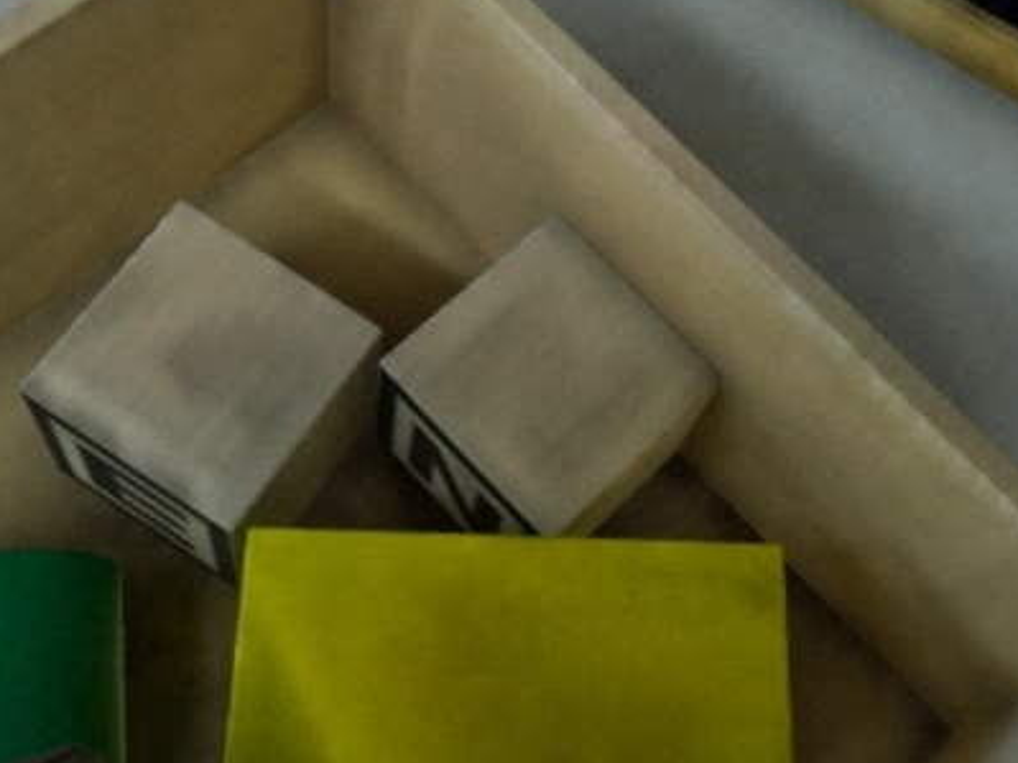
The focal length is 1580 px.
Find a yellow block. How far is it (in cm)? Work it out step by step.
Pixel: (445, 626)
Edge pixels: (232, 679), (788, 688)
Size in pixels = √((788 - 232)² + (688 - 679)²) = 556 px
Real size ≈ 5.9 cm
Distance from the camera = focal length × real size / size in pixels = 1580 × 5.9 / 556 = 16.8 cm
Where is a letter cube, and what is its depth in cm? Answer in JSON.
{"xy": [223, 440], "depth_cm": 17.4}
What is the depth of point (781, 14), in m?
0.253
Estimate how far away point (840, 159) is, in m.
0.244
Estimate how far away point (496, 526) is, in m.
0.189
